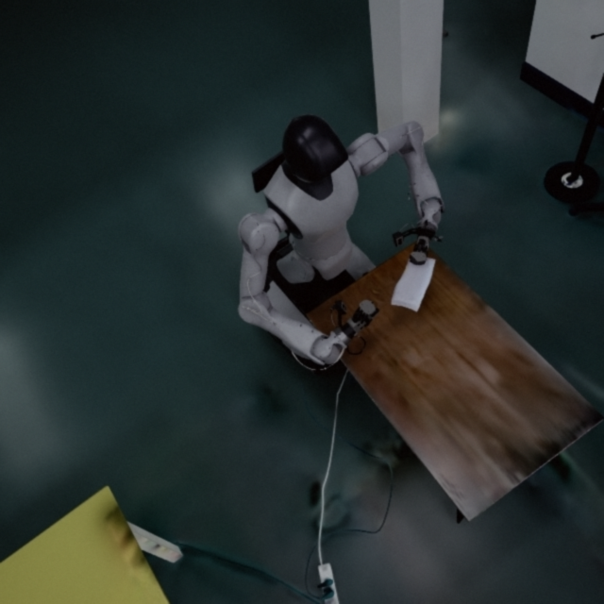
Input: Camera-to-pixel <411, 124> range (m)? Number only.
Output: 2.36
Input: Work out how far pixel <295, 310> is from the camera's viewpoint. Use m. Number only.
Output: 2.99
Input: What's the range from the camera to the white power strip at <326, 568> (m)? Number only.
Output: 2.70
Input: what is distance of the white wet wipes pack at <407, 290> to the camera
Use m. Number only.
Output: 2.32
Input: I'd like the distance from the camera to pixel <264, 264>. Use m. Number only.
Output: 2.17
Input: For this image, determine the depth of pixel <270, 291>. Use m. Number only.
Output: 3.07
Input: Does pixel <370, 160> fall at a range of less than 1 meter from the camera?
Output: No.
